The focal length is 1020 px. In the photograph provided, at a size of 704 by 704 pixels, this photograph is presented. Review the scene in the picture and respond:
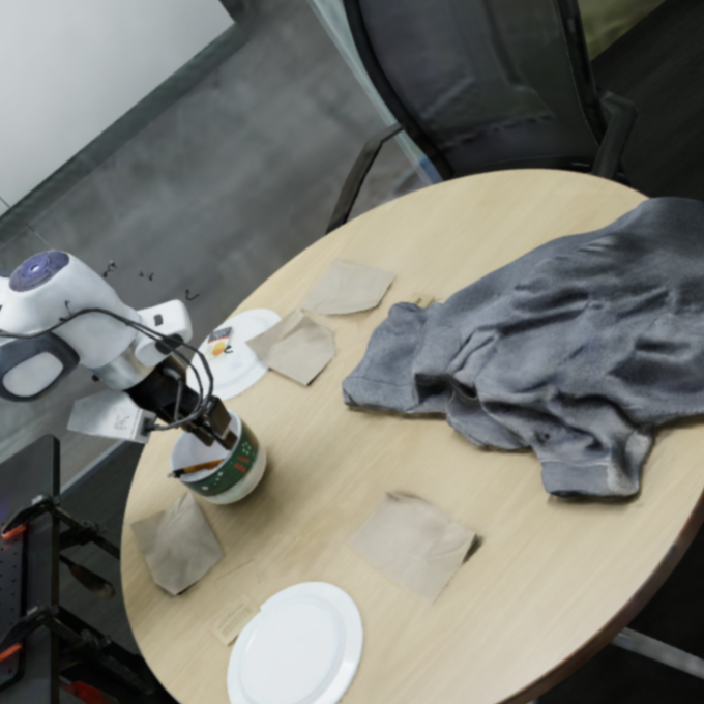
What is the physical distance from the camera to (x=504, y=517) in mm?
1171

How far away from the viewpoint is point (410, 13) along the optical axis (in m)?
1.840

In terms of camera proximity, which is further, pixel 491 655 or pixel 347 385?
pixel 347 385

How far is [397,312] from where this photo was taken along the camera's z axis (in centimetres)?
143.5

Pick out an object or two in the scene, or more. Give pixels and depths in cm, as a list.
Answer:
- gray sweatshirt [540,355]: 115.3 cm
- small paper packet [230,631]: 127.7 cm
- brown napkin [403,554]: 121.2 cm
- white plate [268,686]: 117.9 cm

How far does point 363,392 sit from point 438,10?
2.633 feet

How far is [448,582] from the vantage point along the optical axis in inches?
45.47

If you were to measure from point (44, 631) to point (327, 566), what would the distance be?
1.346 ft

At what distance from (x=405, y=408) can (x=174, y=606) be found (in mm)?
407

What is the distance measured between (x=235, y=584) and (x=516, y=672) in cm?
43.1

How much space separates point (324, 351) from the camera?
5.028ft

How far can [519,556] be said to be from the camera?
1127mm

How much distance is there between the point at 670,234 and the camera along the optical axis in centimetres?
123.4

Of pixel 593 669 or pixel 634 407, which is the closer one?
pixel 634 407

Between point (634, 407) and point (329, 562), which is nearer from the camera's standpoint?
point (634, 407)

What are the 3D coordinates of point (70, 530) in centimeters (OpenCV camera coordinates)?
(-42.9, 27.3, 155.6)

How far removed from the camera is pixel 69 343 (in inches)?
45.26

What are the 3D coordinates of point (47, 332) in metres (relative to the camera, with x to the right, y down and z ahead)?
(-0.325, -0.020, 1.087)
